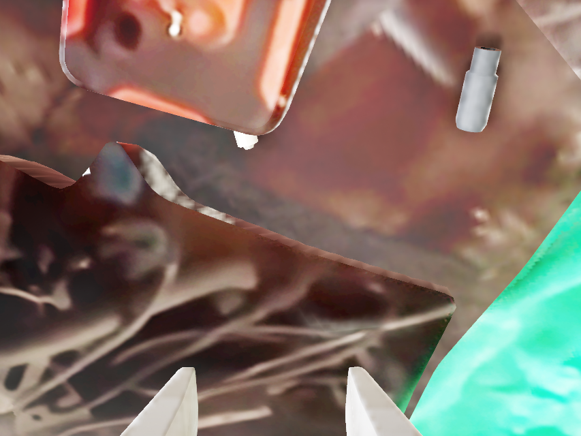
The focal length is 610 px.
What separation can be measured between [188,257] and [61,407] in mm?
90

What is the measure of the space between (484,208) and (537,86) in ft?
0.182

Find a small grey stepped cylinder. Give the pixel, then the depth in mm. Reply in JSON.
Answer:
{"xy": [467, 119], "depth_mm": 244}

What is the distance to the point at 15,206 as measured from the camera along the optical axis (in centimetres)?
21.3

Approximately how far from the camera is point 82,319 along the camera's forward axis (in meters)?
0.229

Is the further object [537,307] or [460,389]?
[460,389]

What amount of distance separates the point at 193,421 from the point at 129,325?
0.115 meters

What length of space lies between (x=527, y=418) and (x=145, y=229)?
0.158 meters

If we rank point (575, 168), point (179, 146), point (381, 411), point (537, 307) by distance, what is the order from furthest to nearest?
point (179, 146), point (575, 168), point (537, 307), point (381, 411)

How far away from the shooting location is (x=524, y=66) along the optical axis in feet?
0.803

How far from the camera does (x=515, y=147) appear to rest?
25.8 centimetres

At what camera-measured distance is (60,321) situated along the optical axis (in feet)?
0.751

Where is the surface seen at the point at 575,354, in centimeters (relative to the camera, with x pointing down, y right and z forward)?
(4.7, 9.9, 21.4)

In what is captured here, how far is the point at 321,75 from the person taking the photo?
0.848 feet

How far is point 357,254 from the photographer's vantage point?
11.36 inches

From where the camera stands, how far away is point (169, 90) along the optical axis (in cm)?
22.1

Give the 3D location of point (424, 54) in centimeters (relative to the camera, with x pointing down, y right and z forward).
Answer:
(-6.6, 5.4, 24.9)

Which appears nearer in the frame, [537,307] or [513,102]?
[537,307]
